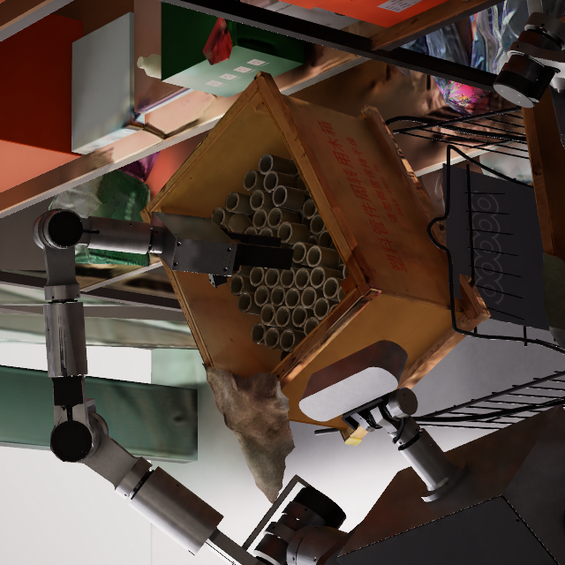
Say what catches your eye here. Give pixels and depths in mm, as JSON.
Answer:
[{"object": "grey brown rag", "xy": [242, 409], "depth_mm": 2677}, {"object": "pipe fitting", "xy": [292, 203], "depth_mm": 2843}, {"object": "dark rectangular plate", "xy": [511, 259], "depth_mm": 2819}]

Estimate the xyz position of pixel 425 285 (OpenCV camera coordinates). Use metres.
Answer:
(0.200, 0.004, 2.680)

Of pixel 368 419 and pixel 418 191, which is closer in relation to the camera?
pixel 368 419

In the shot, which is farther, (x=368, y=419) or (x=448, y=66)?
(x=448, y=66)

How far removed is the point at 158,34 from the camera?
3134 millimetres

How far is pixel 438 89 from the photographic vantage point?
10.795 ft

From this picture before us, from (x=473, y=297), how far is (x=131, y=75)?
789 millimetres

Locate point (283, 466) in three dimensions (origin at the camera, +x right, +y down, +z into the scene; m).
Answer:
(0.002, 0.261, 2.716)

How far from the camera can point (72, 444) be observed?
2524 mm

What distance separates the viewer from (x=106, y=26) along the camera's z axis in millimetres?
3253

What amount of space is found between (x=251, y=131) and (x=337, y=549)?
0.72 metres

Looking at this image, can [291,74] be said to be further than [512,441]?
Yes

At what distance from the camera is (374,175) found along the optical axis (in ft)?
9.21

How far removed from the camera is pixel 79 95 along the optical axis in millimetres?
3293

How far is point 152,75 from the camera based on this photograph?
9.980 feet

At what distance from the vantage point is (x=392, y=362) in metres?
2.15

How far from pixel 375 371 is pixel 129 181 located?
1.72 metres

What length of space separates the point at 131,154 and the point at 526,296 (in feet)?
2.48
